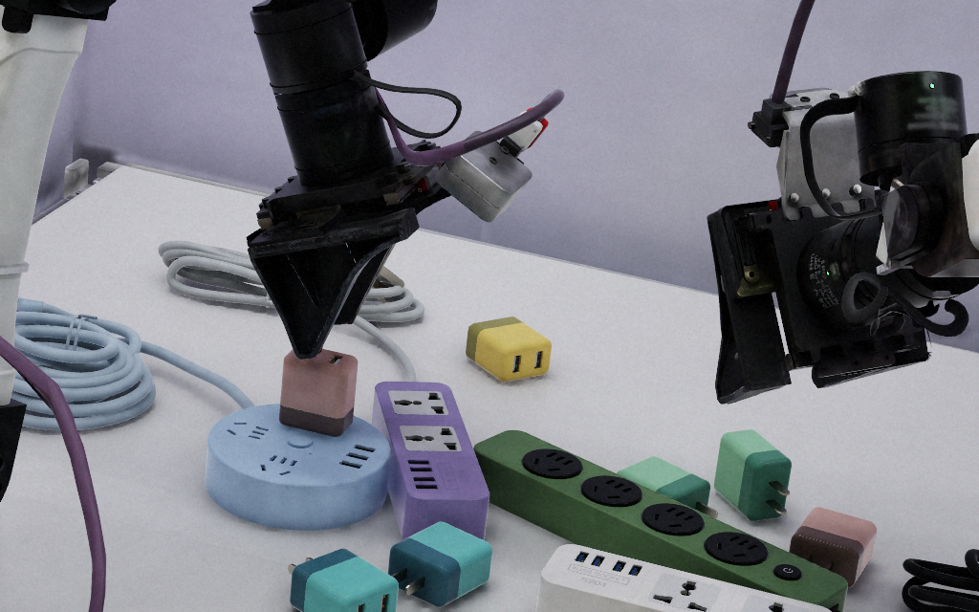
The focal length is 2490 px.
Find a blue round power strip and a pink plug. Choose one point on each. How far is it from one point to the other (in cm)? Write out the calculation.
Blue round power strip: pixel (242, 482), depth: about 144.5 cm
Pink plug: pixel (313, 388), depth: about 148.6 cm
Difference across the image: about 6.5 cm
Depth difference = 148.6 - 144.5 = 4.1 cm
Straight-line distance = sqrt(difference across the image^2 + depth difference^2) = sqrt(6.5^2 + 4.1^2) = 7.7 cm
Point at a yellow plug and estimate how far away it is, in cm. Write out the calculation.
Location: (511, 351)
Edges: (466, 356), (550, 341)
Span in pixels = sqrt((550 - 466)^2 + (356 - 341)^2) = 85 px
Actual span: about 6.0 cm
Depth = focal length * actual span / span in pixels = 2490 * 6.0 / 85 = 175.8 cm
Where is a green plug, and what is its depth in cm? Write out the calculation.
Location: (737, 476)
Edges: (747, 518), (759, 434)
Span in pixels = sqrt((759 - 747)^2 + (518 - 434)^2) = 85 px
Actual span: about 5.5 cm
Depth = focal length * actual span / span in pixels = 2490 * 5.5 / 85 = 161.1 cm
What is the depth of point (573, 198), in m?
1.916
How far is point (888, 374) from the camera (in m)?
1.750
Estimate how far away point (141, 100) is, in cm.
200.6
